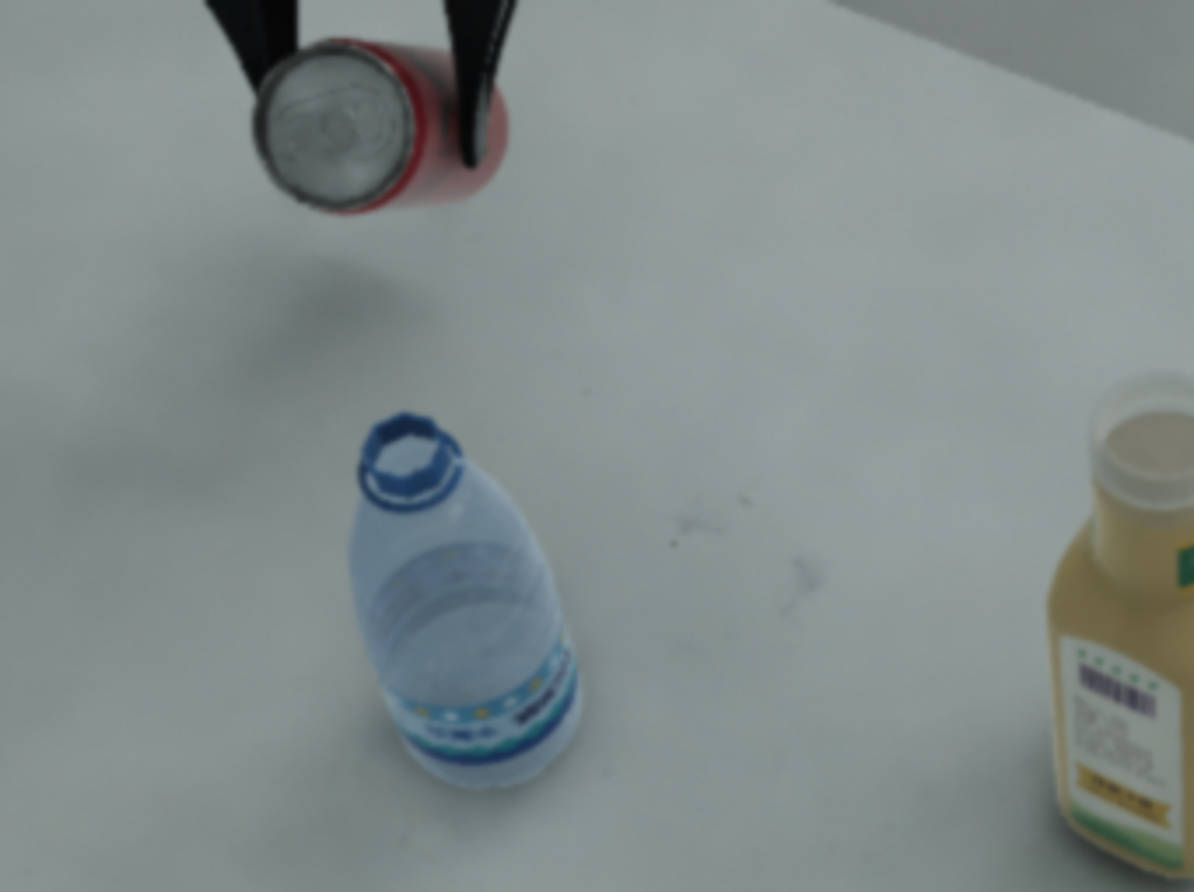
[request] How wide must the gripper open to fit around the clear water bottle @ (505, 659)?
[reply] It's about 6.3 centimeters across.
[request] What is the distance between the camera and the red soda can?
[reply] It's roughly 110.0 centimeters from the lens.
